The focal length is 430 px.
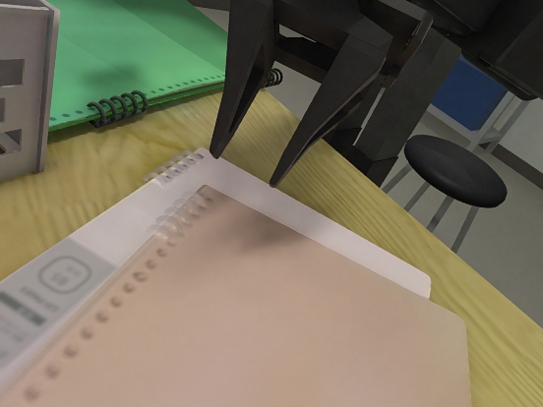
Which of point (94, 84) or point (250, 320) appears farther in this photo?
point (94, 84)

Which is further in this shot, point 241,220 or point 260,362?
point 241,220

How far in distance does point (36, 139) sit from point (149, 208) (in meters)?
0.067

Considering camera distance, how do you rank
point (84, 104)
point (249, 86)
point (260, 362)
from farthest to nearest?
point (84, 104) > point (249, 86) > point (260, 362)

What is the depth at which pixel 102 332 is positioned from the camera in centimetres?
17.5

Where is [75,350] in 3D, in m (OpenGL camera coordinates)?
(-0.075, -0.056, -0.165)

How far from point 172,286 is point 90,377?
5.6 centimetres

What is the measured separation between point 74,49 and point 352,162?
1.648 ft

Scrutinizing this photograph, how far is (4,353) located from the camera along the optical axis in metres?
0.159

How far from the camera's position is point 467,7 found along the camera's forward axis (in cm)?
34.3

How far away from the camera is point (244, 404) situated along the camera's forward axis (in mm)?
172

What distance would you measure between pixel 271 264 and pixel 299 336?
46mm

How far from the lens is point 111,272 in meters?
0.202

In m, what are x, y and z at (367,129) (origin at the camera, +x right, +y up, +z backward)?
(0.159, 0.123, -0.714)

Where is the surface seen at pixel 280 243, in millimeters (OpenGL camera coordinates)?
(6, -24, -257)

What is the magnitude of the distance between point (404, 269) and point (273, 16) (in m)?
0.175

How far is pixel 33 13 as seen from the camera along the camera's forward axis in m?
0.188

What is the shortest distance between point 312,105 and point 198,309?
0.110 metres

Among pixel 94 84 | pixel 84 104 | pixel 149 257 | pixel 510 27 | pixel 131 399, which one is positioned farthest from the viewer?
pixel 510 27

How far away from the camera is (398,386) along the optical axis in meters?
0.205

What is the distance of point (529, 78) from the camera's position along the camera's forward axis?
40.2cm

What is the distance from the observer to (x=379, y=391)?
19.9cm
